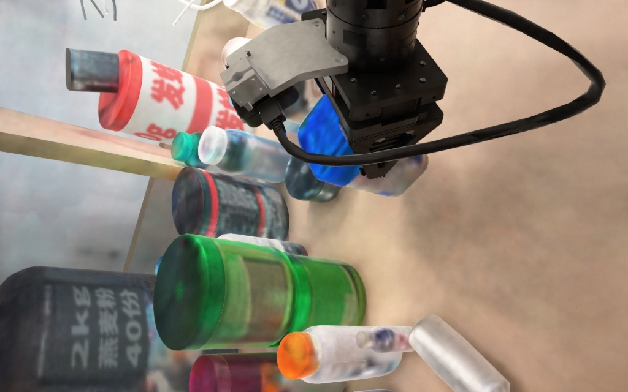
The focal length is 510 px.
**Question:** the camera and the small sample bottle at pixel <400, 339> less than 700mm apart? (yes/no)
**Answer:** Yes.

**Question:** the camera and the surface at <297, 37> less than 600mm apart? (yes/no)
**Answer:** Yes.

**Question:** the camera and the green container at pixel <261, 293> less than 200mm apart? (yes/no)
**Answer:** No.

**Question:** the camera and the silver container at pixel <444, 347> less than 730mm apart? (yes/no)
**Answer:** Yes.

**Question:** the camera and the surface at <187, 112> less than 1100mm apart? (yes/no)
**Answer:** Yes.

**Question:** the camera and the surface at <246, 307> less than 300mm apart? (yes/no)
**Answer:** No.

